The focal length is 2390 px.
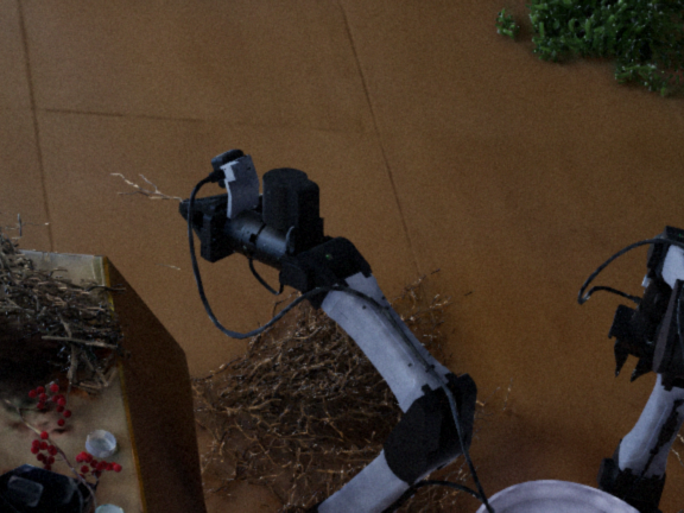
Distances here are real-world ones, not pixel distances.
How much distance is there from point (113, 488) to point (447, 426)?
0.414 metres

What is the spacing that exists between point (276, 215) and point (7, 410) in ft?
1.332

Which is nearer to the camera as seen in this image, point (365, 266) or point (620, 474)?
point (365, 266)

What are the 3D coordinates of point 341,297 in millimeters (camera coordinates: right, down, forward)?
(-1, 50, 2918)

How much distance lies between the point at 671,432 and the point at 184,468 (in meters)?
0.653

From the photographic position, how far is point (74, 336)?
2.904 meters

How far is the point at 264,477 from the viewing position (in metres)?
3.468

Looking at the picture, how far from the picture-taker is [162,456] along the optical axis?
3014 mm

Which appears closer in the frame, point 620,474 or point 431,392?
point 431,392

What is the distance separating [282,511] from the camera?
11.279ft

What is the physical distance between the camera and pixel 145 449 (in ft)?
9.642

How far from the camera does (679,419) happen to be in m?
3.203

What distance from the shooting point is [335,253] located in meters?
2.946

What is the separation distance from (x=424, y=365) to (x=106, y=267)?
1.599 feet

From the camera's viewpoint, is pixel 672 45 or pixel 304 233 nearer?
pixel 304 233

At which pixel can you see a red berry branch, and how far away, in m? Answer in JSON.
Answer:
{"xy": [52, 449], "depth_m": 2.797}

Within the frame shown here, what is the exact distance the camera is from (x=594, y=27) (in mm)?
4499

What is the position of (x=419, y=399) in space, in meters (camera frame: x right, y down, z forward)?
(0.093, 0.171, 2.855)
